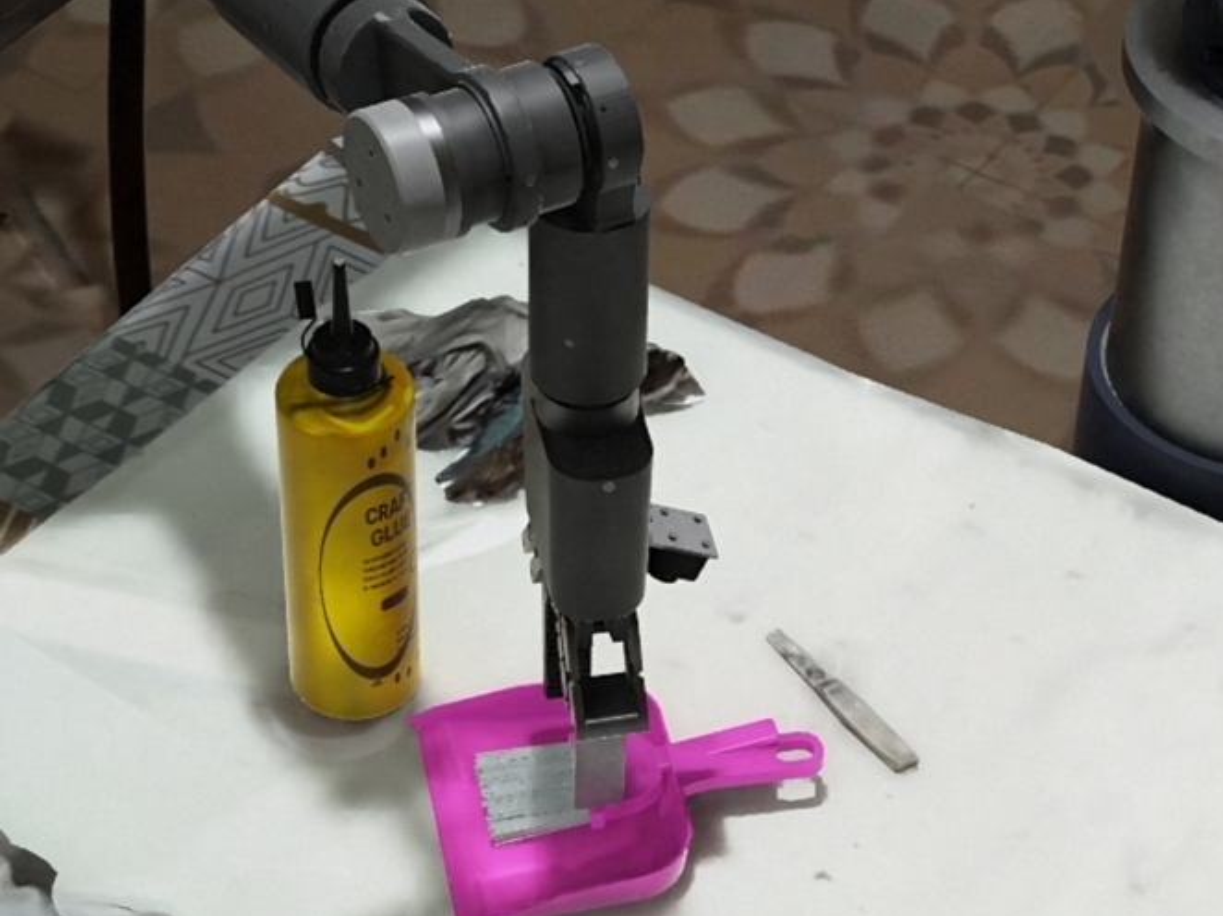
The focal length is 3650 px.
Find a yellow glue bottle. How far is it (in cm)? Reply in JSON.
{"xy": [348, 473], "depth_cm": 157.6}
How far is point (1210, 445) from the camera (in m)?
1.809
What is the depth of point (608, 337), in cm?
143.1
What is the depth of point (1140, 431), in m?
1.825
